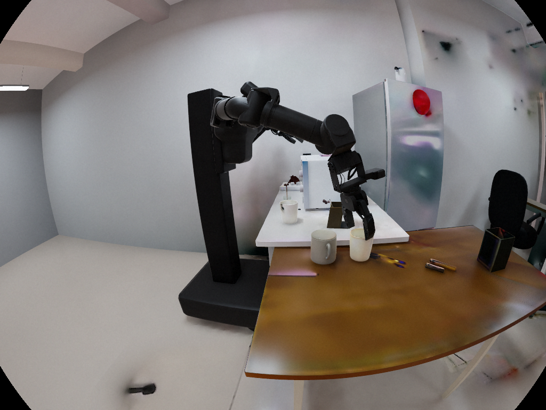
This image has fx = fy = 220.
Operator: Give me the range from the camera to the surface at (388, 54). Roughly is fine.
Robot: 58 inches
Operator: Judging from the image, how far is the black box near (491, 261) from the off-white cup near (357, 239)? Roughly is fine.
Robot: 20 inches
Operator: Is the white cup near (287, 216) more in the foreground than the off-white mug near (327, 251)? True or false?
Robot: False
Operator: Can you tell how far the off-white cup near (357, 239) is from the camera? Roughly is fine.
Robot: 25 inches
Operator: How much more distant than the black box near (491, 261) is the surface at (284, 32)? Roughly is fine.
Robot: 44 inches
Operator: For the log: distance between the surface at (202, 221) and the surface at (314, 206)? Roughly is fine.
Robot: 26 inches
